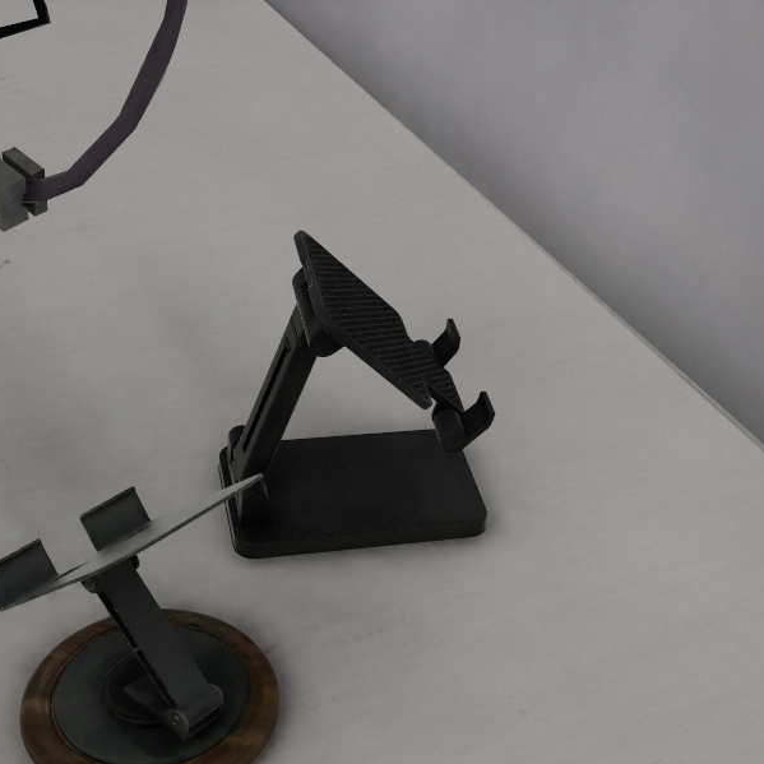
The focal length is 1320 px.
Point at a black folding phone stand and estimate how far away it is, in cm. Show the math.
Position in the image: (323, 508)
Opposite edges: (348, 549), (368, 285)
Size in pixels = √((368 − 348)² + (549 − 285)²) = 265 px
Actual size ≈ 11.7 cm
Depth = focal length × actual size / size in pixels = 1320 × 11.7 / 265 = 58.3 cm
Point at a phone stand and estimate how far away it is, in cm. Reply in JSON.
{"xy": [121, 713], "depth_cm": 48.8}
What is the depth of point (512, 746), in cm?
51.9
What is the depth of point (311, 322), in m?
0.529
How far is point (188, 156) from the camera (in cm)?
84.3
